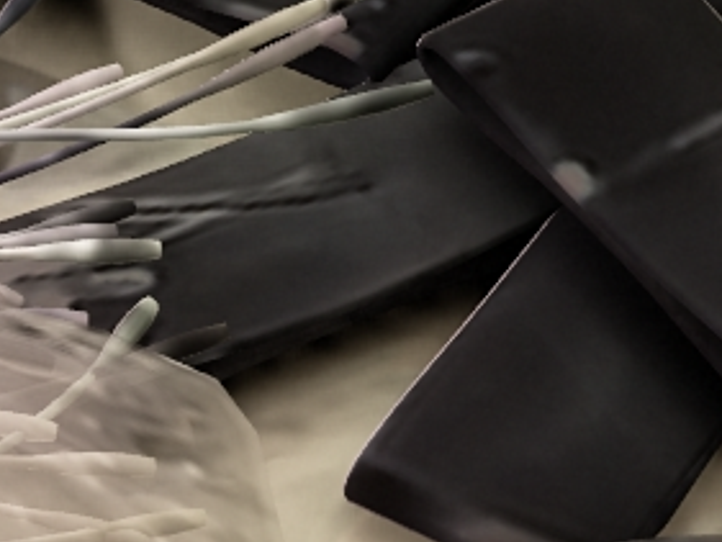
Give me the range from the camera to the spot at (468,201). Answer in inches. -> 20.0 inches
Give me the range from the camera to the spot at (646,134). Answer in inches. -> 19.9 inches
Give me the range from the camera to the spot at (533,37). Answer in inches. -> 20.1 inches
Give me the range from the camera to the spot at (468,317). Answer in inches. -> 20.0 inches
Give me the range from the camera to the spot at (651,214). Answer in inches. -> 19.6 inches
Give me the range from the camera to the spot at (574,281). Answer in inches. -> 19.7 inches
